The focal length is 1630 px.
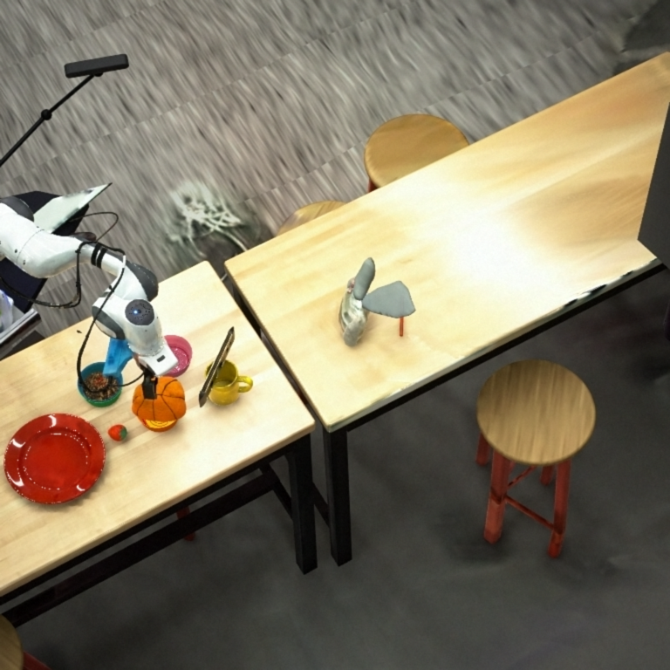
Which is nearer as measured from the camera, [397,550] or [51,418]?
[51,418]

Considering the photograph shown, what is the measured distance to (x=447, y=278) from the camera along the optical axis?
445.5cm

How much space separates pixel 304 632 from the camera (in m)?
4.952

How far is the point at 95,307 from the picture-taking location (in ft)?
12.688

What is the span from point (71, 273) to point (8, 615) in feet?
4.441

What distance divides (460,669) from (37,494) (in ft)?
4.885

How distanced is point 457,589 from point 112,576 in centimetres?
105.6

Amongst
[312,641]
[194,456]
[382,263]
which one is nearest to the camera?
[194,456]

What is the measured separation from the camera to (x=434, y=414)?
17.435 ft

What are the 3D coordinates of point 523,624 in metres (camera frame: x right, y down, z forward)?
(0.575, 0.880, 4.949)

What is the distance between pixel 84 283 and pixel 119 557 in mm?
1159

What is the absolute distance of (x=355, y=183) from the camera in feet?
18.977

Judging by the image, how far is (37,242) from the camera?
153.33 inches

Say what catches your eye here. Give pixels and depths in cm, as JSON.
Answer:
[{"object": "yellow cup", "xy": [222, 393], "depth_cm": 420.4}, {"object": "black spirit level", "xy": [218, 360], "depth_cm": 417.1}, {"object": "stool", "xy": [534, 419], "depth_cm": 458.9}, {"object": "red plate", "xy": [58, 468], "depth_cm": 417.1}]

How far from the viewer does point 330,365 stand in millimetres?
4322

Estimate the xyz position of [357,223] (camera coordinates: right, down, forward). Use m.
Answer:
(0.062, -0.312, 4.558)

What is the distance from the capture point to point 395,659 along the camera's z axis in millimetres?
4903

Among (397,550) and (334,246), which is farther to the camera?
(397,550)
